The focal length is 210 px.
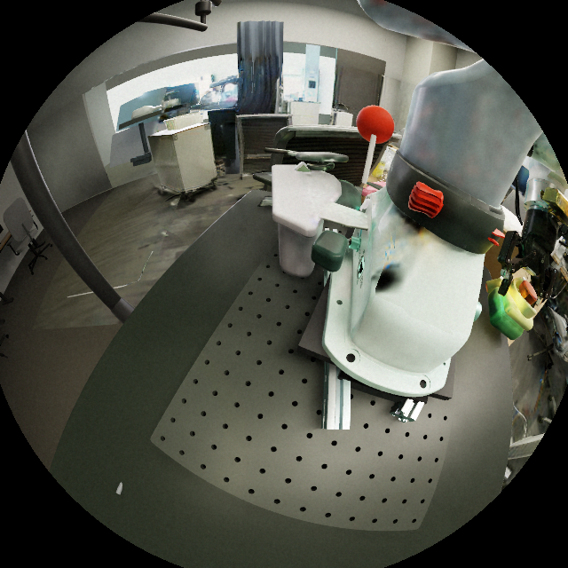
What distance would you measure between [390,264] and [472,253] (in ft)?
0.243

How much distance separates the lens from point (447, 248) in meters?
0.117

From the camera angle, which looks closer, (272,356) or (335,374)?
(335,374)

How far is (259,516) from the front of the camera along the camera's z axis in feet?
0.351

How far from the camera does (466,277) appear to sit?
11.3cm

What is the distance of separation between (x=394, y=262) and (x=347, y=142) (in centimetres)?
54.9

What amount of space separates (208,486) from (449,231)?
0.304m

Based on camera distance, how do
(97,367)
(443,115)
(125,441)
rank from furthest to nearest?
(97,367) > (125,441) > (443,115)

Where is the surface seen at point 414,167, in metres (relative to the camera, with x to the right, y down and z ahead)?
(0.100, -0.090, 0.120)

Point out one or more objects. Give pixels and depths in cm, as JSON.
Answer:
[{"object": "stop button", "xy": [513, 308], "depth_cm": 17.0}]

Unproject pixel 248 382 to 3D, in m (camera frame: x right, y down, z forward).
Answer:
(-0.036, 0.103, 0.196)

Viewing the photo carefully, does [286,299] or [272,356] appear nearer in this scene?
[272,356]

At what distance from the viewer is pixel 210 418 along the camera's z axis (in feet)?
0.538

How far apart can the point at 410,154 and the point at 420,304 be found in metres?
0.117

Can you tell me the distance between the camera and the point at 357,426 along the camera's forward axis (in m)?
0.160

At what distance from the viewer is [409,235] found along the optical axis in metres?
0.132

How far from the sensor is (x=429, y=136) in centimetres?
9.6

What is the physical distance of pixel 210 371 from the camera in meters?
0.196
